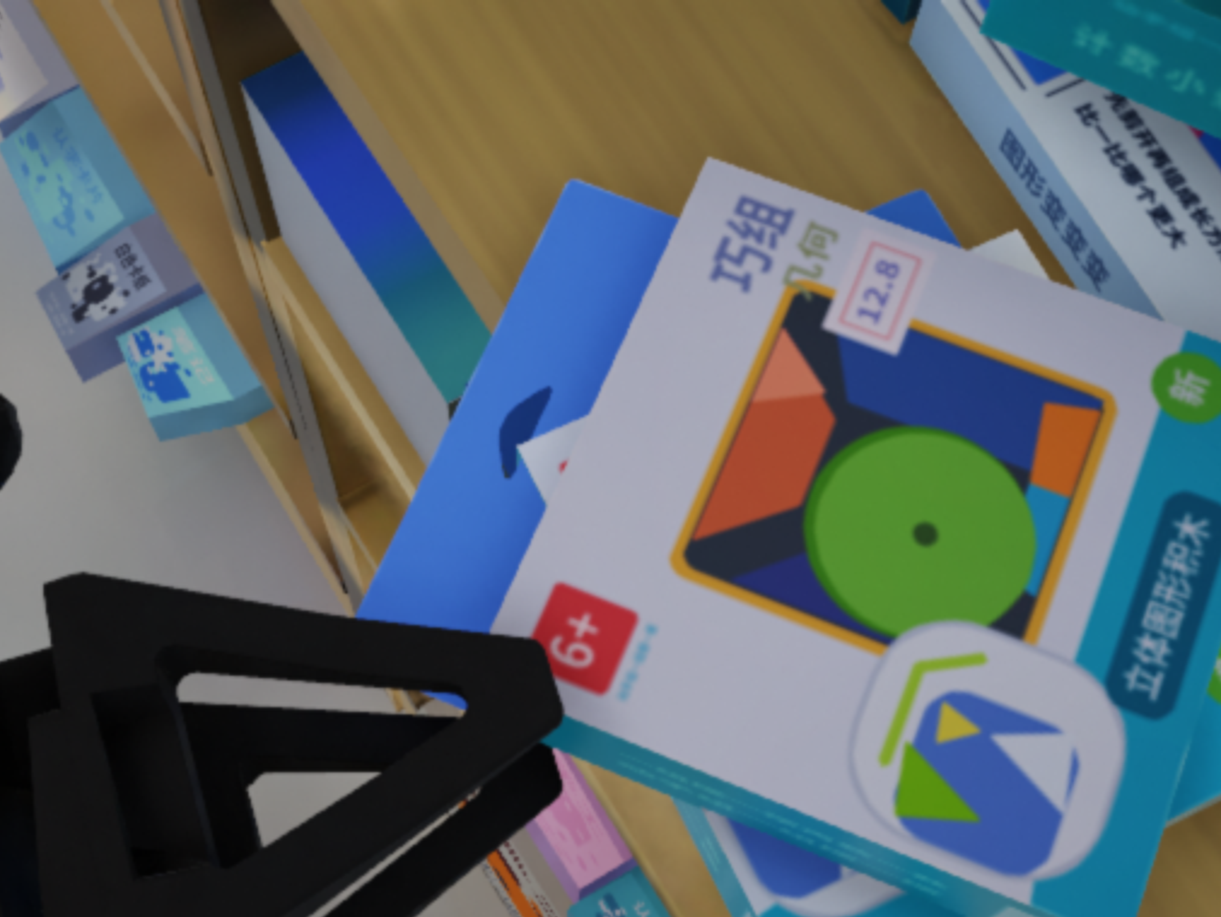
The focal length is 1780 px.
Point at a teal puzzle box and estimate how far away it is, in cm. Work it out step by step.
Pixel: (886, 556)
Edge pixels: (460, 403), (1211, 676)
Size in the image = sqrt((1211 - 460)^2 + (676 - 403)^2) = 799 px
True size: about 15.0 cm
Depth = focal length * true size / size in the image = 1780 * 15.0 / 799 = 33.4 cm
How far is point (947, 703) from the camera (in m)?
0.309
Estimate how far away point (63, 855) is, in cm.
26.1
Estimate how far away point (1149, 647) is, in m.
0.313
